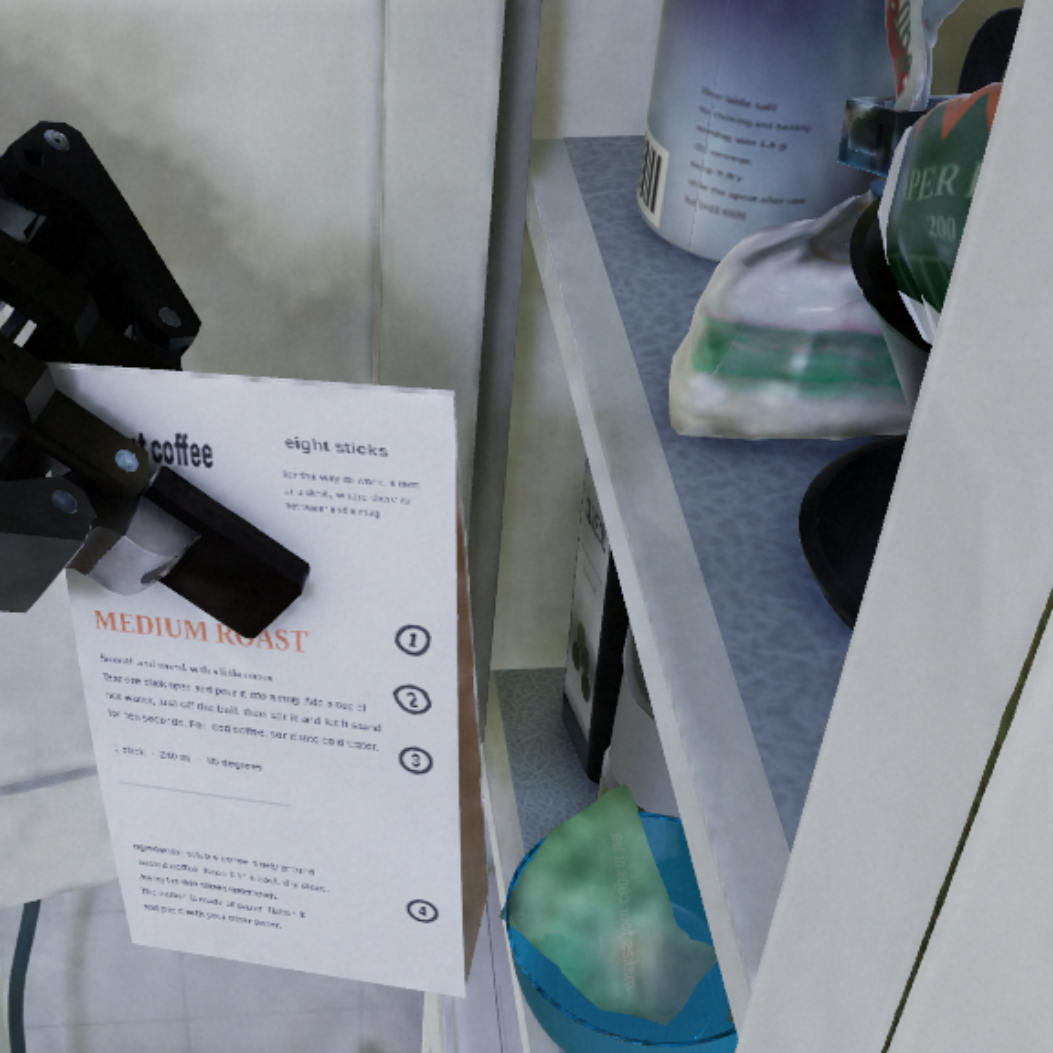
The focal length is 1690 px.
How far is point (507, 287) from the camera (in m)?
0.674
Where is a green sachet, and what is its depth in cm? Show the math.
Position in the image: (595, 878)
Opposite edges: (548, 835), (698, 981)
Span in the image = √((698 − 548)² + (981 − 835)²) = 209 px
Actual span ≈ 8.8 cm
Depth = focal length × actual span / span in the image = 1690 × 8.8 / 209 = 71.2 cm
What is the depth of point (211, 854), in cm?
38.9
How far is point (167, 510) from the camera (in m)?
0.327
